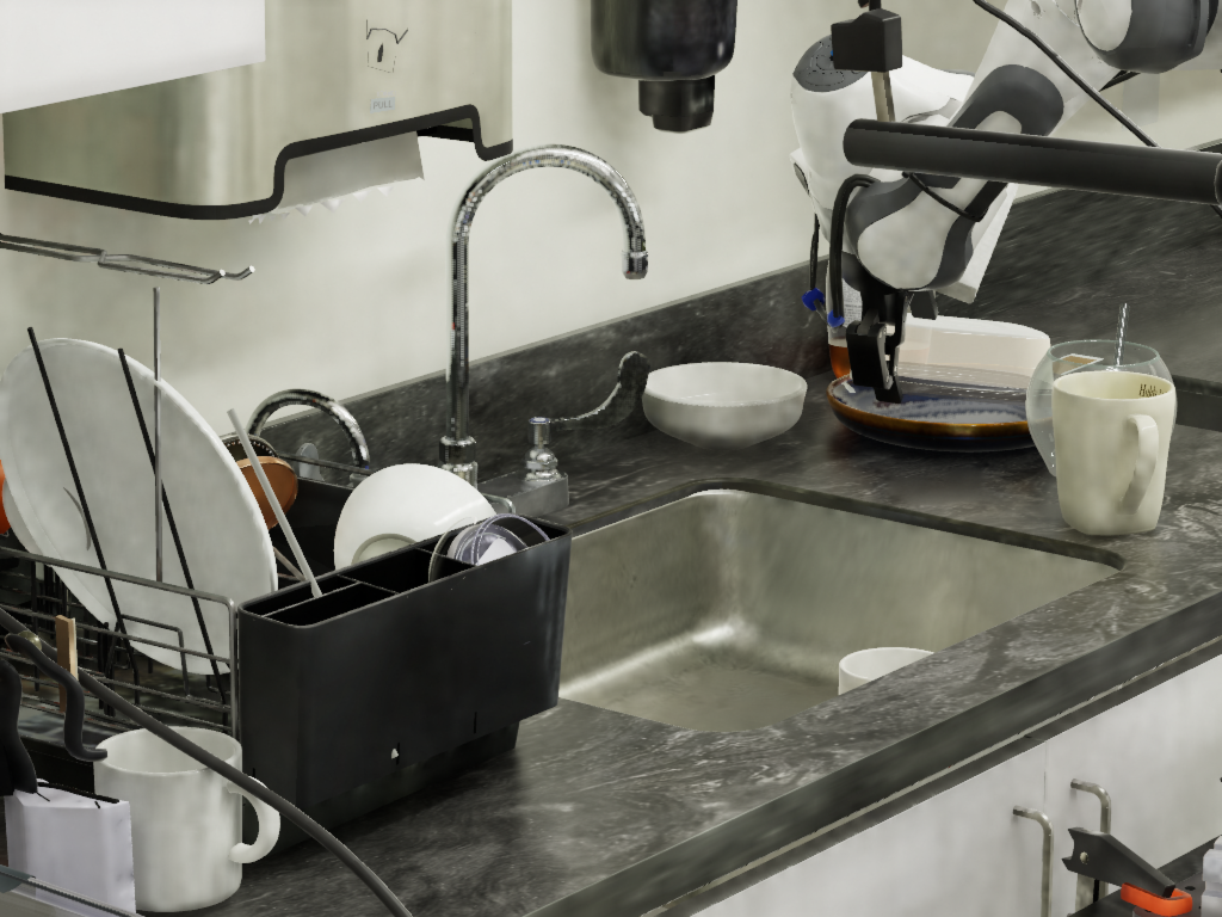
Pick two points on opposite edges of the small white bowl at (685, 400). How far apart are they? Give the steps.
Real size ~ 13.0 cm
Opposite edges: (643, 405), (803, 405)
Apparent size = 803 - 643 = 160 px
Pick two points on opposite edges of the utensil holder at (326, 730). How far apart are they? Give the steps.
Real size ~ 12.6 cm
Opposite edges: (374, 556), (441, 752)
Apparent size = sqrt((441 - 374)**2 + (752 - 556)**2) = 207 px
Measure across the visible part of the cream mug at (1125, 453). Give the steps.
Real size ~ 8.6 cm
Opposite edges: (1054, 453), (1168, 453)
Apparent size = 1168 - 1054 = 114 px
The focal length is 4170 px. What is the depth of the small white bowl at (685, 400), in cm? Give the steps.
Depth = focal length * real size / apparent size = 4170 * 13.0 / 160 = 338.8 cm
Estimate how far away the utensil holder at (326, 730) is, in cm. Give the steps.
Depth = focal length * real size / apparent size = 4170 * 12.6 / 207 = 253.8 cm
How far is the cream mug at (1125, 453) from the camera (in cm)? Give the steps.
Depth = focal length * real size / apparent size = 4170 * 8.6 / 114 = 314.6 cm
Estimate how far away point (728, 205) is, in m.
3.533
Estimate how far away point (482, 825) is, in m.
2.557
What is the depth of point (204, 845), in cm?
240.4
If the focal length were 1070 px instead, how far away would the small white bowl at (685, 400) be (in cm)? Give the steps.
Depth = focal length * real size / apparent size = 1070 * 13.0 / 160 = 86.9 cm
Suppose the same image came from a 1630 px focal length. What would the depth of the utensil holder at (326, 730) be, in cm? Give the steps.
Depth = focal length * real size / apparent size = 1630 * 12.6 / 207 = 99.2 cm
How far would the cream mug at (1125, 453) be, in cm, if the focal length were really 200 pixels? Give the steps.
Depth = focal length * real size / apparent size = 200 * 8.6 / 114 = 15.1 cm
